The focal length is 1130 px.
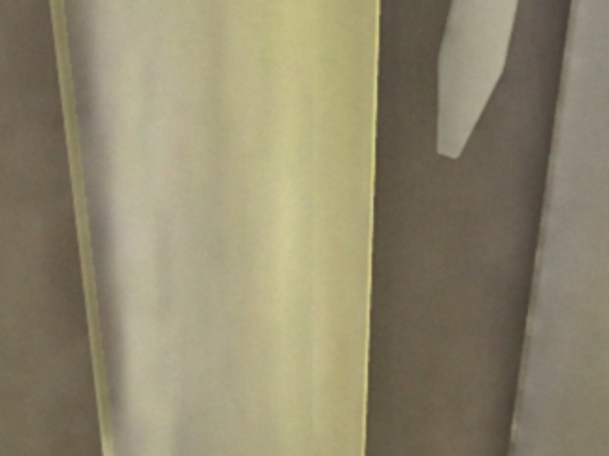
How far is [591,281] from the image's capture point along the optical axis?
0.13 metres

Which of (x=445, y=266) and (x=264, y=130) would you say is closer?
(x=264, y=130)

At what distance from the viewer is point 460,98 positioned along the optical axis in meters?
0.12

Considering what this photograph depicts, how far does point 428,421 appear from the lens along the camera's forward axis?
0.465 feet

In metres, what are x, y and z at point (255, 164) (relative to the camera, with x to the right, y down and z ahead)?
(-0.004, -0.005, 0.084)

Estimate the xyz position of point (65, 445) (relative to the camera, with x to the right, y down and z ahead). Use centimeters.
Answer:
(-3.2, 2.9, 14.9)

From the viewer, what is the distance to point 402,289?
134 mm

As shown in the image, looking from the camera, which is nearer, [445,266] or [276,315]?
[276,315]

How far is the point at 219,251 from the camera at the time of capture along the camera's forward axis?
86mm

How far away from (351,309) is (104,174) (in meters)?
0.02

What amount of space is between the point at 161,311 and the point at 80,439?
6.5cm

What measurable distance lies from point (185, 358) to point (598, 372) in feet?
0.20

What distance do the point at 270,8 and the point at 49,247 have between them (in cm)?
6.6

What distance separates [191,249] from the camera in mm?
86

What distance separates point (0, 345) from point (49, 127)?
31 mm

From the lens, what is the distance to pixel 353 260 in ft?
0.31

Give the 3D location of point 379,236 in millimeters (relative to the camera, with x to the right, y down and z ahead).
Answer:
(9, 1, 131)

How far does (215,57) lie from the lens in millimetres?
80

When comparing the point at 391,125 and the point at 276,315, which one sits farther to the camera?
the point at 391,125

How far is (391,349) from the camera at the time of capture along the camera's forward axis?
13.8cm

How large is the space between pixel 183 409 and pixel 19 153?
5.0 cm
